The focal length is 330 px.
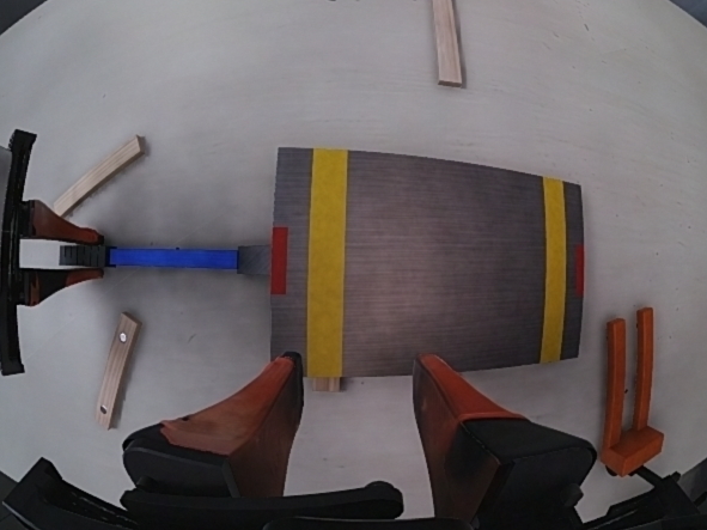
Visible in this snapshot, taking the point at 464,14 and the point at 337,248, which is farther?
the point at 464,14

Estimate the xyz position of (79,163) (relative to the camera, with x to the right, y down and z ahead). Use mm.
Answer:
(-243, -92, 212)

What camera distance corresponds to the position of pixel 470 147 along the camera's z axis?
0.21 meters

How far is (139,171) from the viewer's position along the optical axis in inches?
8.33

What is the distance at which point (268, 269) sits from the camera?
0.19m

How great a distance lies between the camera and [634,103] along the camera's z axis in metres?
0.21

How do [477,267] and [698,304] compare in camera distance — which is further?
[698,304]

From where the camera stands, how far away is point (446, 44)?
0.21 meters

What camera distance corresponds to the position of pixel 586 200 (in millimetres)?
212

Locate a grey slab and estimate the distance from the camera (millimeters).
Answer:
(377,261), 169 millimeters

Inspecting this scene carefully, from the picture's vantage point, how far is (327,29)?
21.5cm

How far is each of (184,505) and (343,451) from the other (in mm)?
196

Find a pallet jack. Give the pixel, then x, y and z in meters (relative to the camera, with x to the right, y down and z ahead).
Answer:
(619, 445), at (0.231, 0.156, 0.189)

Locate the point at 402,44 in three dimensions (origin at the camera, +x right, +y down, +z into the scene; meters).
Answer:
(0.038, -0.171, 0.214)

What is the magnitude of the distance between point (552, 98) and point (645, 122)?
0.13 metres

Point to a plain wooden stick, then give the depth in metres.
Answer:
[440, 4], 0.208 metres

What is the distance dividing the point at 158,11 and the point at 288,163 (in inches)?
10.17

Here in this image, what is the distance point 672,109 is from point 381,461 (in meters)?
0.47

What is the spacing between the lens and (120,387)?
20.4 centimetres

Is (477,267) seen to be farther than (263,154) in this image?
No
